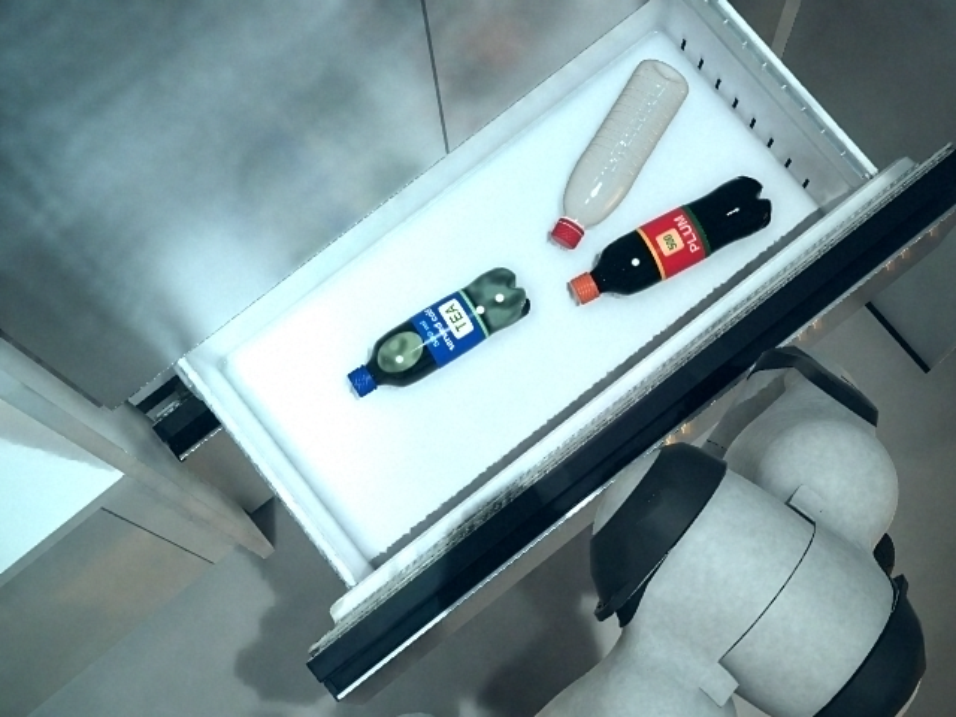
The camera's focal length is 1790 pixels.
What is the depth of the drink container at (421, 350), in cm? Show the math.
Real size: about 18.1 cm
Edges: (370, 375), (518, 286)
Size in pixels = sqrt((518 - 370)^2 + (375 - 286)^2) = 173 px
Distance = focal length * real size / size in pixels = 1790 * 18.1 / 173 = 187.3 cm
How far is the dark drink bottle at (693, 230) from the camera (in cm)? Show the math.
Real size: about 19.7 cm
Edges: (594, 283), (760, 196)
Size in pixels = sqrt((760 - 594)^2 + (283 - 196)^2) = 187 px
Distance = focal length * real size / size in pixels = 1790 * 19.7 / 187 = 188.6 cm
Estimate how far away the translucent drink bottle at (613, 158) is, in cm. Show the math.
Real size: about 20.1 cm
Edges: (573, 223), (672, 66)
Size in pixels = sqrt((672 - 573)^2 + (223 - 66)^2) = 186 px
Distance = focal length * real size / size in pixels = 1790 * 20.1 / 186 = 193.4 cm
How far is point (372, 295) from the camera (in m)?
1.954
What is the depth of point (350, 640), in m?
1.658
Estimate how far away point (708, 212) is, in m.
1.894
